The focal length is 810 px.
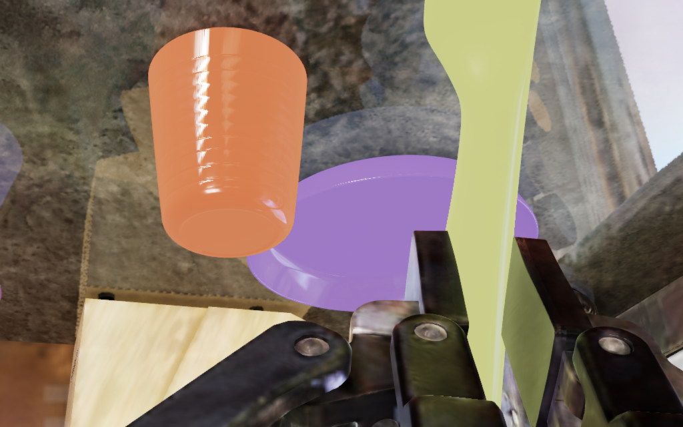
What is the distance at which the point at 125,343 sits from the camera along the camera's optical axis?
1.891ft

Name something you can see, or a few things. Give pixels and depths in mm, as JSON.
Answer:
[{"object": "orange cup", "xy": [199, 91], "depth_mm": 349}]

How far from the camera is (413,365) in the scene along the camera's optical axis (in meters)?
0.114

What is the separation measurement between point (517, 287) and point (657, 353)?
0.031 meters

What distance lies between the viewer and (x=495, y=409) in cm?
10.0

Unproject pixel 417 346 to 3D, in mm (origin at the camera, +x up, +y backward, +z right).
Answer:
(-20, -119, 11)

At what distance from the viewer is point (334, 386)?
4.53 inches

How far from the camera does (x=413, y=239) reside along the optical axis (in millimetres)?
162

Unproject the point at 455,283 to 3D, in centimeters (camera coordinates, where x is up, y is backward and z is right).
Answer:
(-1.2, -14.4, 2.0)

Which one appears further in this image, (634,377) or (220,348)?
(220,348)

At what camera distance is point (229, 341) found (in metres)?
0.602

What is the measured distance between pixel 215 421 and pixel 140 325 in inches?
19.96

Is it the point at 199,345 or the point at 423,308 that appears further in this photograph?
the point at 199,345

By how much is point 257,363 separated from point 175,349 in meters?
0.493

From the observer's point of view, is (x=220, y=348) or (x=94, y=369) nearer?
(x=94, y=369)

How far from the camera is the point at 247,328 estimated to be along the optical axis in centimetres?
61.2

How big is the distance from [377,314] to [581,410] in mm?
36

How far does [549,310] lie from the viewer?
0.452 feet
